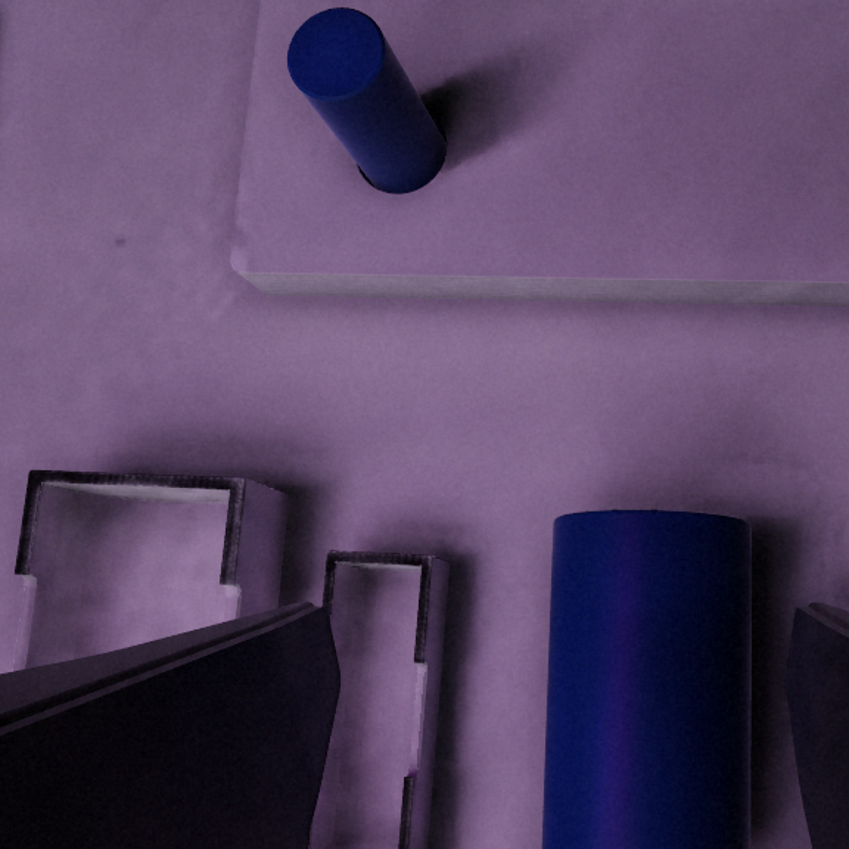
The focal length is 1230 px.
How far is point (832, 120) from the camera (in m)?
0.21
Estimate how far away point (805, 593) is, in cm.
21.4
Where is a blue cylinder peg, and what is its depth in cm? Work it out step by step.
Pixel: (364, 92)
Opposite edges: (327, 125), (408, 77)
Span in pixels = √((408 − 327)² + (125 − 77)²) = 94 px
True span ≈ 1.5 cm
Depth = focal length × true span / span in pixels = 1230 × 1.5 / 94 = 19.6 cm
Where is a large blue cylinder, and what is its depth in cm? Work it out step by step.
Pixel: (644, 780)
Opposite edges: (548, 678), (751, 680)
Span in pixels = √((751 − 548)² + (680 − 678)²) = 203 px
True span ≈ 3.1 cm
Depth = focal length × true span / span in pixels = 1230 × 3.1 / 203 = 18.8 cm
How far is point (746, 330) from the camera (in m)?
0.22
